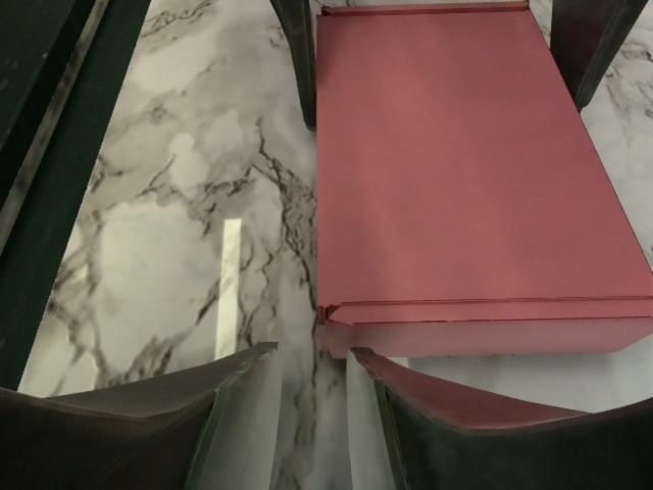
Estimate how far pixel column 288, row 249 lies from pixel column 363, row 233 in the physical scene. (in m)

0.035 m

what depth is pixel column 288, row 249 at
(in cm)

13.2 cm

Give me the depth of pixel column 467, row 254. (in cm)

10.1 cm

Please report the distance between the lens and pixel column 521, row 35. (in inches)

5.7 in

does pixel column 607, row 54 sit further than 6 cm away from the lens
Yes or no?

yes

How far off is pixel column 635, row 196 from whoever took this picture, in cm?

13.9 cm

